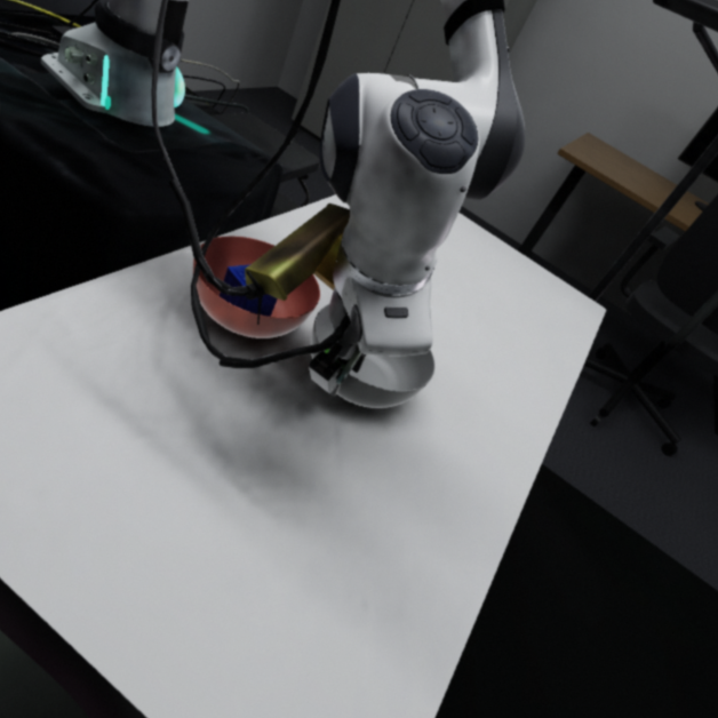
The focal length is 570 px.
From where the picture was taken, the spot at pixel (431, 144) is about 0.399 m away.
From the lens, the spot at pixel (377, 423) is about 0.738 m away.
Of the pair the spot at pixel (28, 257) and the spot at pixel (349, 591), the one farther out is the spot at pixel (28, 257).
